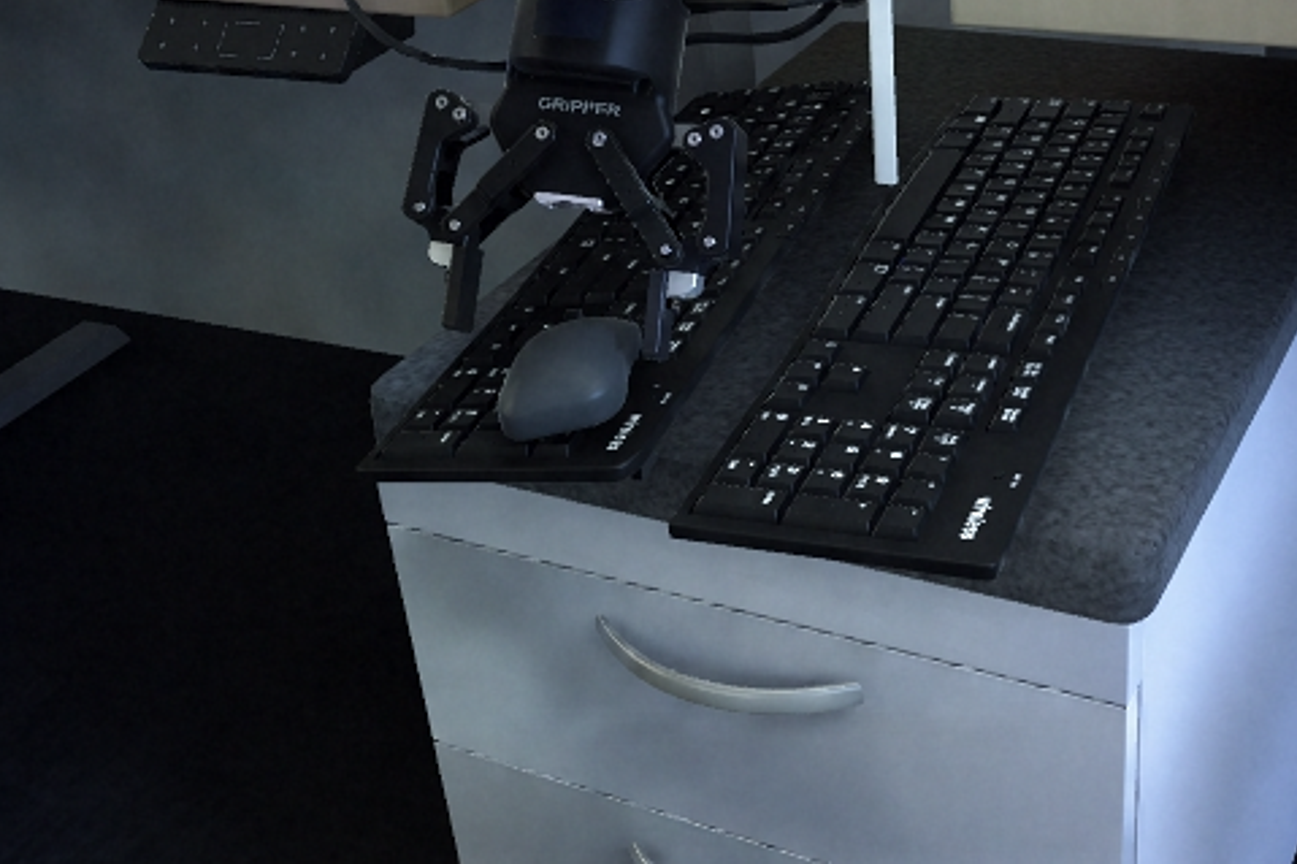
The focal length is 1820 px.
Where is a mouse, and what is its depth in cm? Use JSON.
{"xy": [597, 366], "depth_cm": 76.6}
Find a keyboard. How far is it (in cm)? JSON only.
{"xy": [951, 369], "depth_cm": 80.0}
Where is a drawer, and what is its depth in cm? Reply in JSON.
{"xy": [680, 724], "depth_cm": 89.2}
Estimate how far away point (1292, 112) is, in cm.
106.9
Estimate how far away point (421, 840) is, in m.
1.398
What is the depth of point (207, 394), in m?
2.064
